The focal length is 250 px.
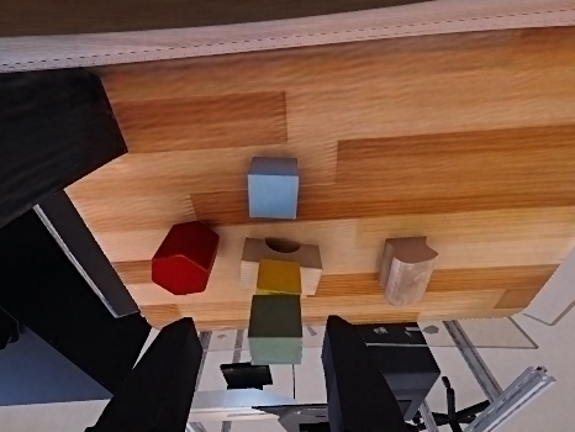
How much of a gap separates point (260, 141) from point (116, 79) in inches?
3.38

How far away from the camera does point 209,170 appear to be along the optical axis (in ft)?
0.564

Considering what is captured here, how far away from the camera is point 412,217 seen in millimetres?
196

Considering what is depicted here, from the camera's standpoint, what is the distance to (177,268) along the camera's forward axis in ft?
0.537

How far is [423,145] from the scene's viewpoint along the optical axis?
166 millimetres

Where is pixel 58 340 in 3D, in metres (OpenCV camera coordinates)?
(-0.325, 0.176, 0.333)

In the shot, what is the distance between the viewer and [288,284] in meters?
0.159

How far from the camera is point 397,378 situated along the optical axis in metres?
0.473

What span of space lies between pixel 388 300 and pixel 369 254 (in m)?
0.040

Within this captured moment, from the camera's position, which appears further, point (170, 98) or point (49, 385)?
point (49, 385)

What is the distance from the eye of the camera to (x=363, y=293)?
241mm

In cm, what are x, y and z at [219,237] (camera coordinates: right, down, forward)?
(-5.6, 1.8, 19.7)

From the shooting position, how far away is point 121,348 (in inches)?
17.33

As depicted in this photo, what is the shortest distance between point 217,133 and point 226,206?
0.172 feet

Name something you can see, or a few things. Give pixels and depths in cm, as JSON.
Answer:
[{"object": "green cube", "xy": [285, 321], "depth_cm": 13.7}, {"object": "wooden block", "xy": [401, 267], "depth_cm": 18.3}, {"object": "red hexagonal prism", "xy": [170, 270], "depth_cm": 16.5}, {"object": "yellow cube", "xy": [272, 282], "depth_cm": 15.8}, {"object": "blue cube", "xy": [267, 203], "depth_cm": 15.2}]

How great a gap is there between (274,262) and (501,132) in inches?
6.53

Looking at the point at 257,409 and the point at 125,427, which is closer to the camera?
the point at 125,427

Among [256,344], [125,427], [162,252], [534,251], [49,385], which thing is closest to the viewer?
[125,427]
